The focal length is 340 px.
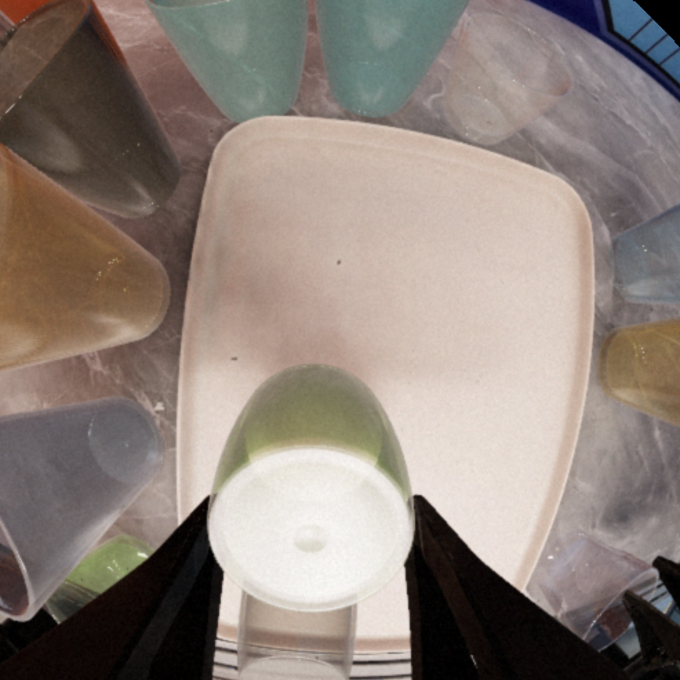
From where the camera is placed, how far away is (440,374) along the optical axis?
199 mm

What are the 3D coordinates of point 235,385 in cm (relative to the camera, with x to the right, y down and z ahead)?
(-6.2, 2.7, 19.0)

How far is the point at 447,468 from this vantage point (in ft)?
0.654

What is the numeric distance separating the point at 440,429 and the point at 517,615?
0.530 ft

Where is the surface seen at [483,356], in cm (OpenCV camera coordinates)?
(9.1, 0.9, 20.1)

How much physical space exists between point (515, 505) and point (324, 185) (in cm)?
25.5

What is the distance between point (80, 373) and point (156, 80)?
24.1 cm

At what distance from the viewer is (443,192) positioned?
19.9 cm

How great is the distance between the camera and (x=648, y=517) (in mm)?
222

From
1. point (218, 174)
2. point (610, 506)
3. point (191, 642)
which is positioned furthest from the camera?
point (610, 506)

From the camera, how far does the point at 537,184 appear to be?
7.91 inches

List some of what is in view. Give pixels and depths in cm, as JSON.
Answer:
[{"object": "teal glass", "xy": [381, 51], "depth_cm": 12.6}, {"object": "greyish-blue glass", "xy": [44, 486], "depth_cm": 7.7}, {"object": "grey glass", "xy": [94, 122], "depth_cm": 9.0}, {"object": "small colourless glass", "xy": [512, 65], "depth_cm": 16.1}, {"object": "green glass", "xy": [287, 473], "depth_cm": 7.1}, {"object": "yellow glass", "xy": [48, 300], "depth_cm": 7.7}]

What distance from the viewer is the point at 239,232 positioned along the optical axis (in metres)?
0.191

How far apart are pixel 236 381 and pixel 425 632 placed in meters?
0.162

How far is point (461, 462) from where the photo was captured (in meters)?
0.200

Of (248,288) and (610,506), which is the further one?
(610,506)

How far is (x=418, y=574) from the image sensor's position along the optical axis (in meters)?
0.075
